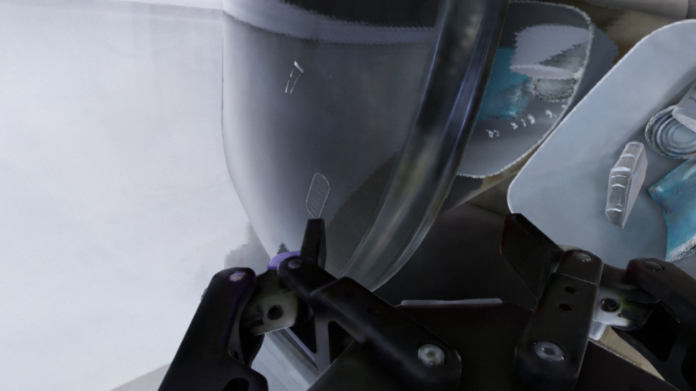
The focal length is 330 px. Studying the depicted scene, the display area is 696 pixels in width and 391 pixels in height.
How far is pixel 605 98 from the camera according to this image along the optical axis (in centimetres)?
38.6

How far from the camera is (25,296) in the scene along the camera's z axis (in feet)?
1.535

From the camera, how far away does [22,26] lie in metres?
0.390

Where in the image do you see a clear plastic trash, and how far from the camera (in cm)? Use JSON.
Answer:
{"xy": [623, 203], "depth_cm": 49.8}

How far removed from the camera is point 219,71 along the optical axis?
1.750ft

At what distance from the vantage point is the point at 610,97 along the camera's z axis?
389mm

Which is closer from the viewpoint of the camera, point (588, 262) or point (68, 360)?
point (588, 262)

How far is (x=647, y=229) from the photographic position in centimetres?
50.1

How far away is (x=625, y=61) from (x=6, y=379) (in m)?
0.880

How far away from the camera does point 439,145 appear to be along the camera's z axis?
16.8 centimetres

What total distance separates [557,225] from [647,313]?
417 mm

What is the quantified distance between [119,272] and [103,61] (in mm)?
315

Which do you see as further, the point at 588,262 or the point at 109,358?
the point at 109,358

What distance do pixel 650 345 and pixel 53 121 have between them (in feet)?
1.941

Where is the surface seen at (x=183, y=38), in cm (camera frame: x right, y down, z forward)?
(-23.9, -23.0, 49.0)

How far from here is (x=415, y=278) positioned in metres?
0.521

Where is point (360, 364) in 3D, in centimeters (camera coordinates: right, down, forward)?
(0.3, 3.9, 7.7)

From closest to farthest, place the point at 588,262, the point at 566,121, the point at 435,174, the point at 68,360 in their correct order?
the point at 588,262
the point at 435,174
the point at 566,121
the point at 68,360
